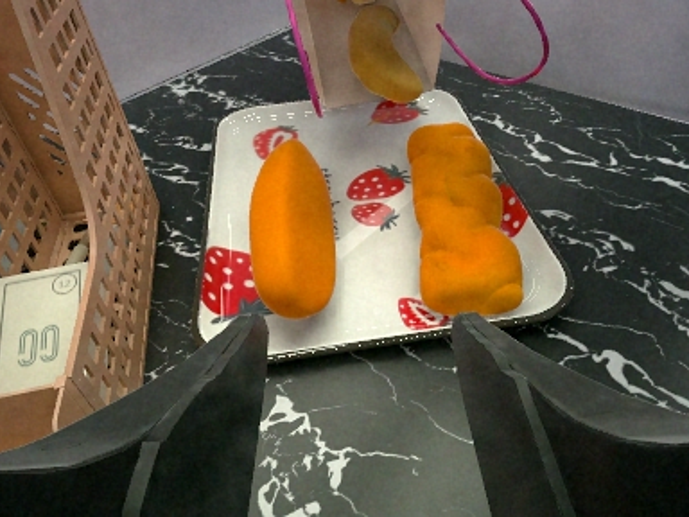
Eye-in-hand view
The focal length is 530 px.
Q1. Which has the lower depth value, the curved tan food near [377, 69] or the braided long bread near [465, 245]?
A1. the braided long bread

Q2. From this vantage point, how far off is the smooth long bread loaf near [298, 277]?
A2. roughly 32.2 cm

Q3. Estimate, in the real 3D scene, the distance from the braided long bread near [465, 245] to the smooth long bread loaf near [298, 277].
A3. roughly 11.9 cm

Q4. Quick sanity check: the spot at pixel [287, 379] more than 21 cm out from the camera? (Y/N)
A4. Y

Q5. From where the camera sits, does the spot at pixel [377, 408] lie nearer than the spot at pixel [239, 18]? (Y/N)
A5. Y

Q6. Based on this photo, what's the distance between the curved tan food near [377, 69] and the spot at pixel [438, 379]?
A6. roughly 28.3 cm

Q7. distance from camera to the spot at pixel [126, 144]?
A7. roughly 41.7 cm

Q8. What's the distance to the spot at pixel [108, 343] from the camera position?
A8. roughly 30.0 cm

